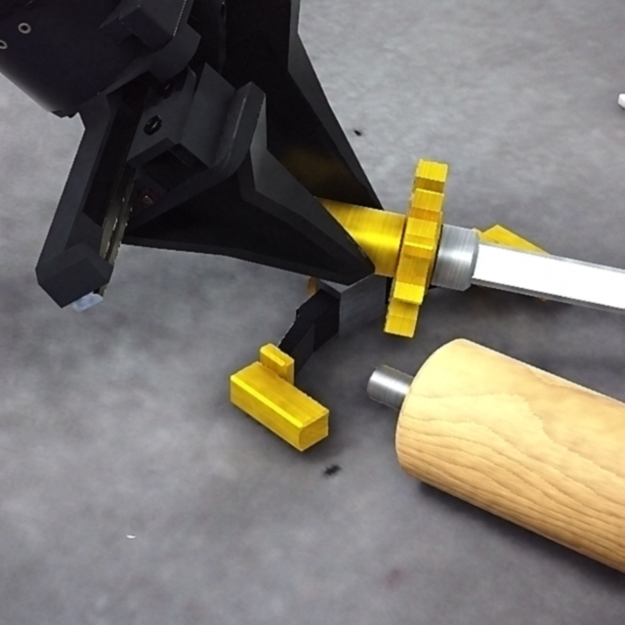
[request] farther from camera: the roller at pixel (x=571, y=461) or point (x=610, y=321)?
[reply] point (x=610, y=321)
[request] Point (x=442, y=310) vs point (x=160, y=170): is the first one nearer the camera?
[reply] No
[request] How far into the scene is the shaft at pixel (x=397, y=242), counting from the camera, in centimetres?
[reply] 50.9
